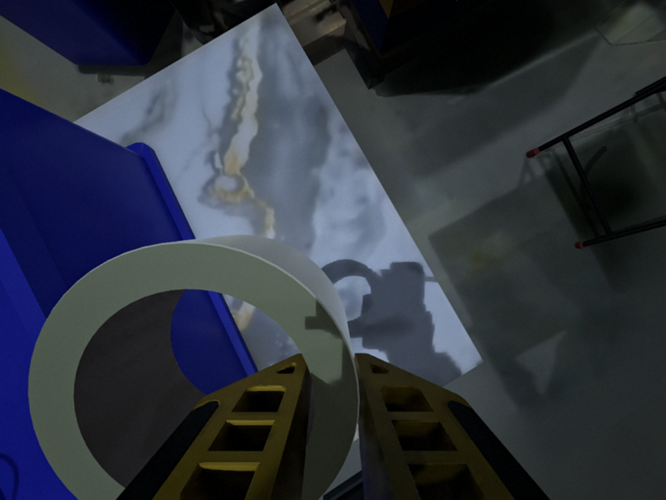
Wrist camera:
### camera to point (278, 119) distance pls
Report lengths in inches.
14.5

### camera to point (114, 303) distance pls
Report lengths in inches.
3.0

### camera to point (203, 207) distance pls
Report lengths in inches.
14.4

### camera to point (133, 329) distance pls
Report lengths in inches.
3.9

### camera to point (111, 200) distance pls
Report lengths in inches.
10.2

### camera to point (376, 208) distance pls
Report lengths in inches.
14.6

